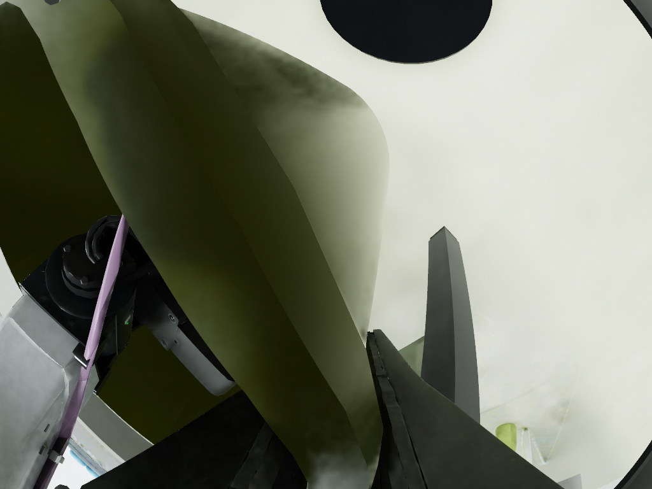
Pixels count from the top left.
1. Measure how far the surface at column 18, row 258 and the surface at column 335, row 259 are from each other. Measure in inches.
10.6 inches
2. what's the real distance the surface at column 122, row 394 to the surface at column 123, row 438
Measure in inches.
24.0 inches
3. Give me the depth of the surface at column 123, row 438. Measure in inches.
19.9 inches
4. The surface at column 122, row 394 — depth? Measure in inches.
7.2 inches
5. The surface at column 100, row 280 vs the surface at column 182, row 404, which is nearer the lens?
The surface at column 100, row 280
6. Of the surface at column 18, row 258 and the surface at column 335, row 259, is the latter farther from the camera?
No
